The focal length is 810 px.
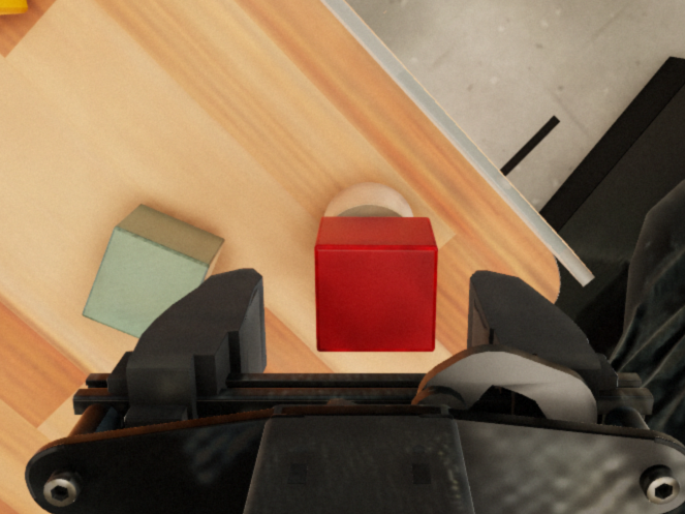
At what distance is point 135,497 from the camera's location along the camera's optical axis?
12.6 centimetres

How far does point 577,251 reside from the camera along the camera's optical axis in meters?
0.667

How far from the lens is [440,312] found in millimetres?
265

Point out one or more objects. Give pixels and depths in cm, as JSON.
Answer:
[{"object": "red cube", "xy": [374, 289], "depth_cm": 20.2}, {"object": "natural wood cylinder", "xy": [375, 198], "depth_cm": 23.2}]

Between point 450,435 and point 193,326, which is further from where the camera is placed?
point 193,326

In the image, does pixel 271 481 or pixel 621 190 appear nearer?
pixel 271 481

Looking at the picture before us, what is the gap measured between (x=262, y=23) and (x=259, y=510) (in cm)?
17.4

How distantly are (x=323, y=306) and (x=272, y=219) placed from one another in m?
0.062

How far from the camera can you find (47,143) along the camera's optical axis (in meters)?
0.253

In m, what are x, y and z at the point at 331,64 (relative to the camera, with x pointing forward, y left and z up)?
(0.243, 0.003, 0.057)

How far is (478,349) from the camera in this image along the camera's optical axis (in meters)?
0.127

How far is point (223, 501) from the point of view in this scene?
0.412ft

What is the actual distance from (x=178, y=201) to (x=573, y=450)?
16.7 centimetres

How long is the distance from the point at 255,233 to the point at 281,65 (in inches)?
2.07

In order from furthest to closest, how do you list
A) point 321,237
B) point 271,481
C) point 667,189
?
1. point 667,189
2. point 321,237
3. point 271,481

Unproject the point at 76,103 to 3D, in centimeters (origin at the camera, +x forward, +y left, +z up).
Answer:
(24.9, 8.0, 4.6)

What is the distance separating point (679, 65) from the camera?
2.371 feet

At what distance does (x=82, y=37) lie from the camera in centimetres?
24.3
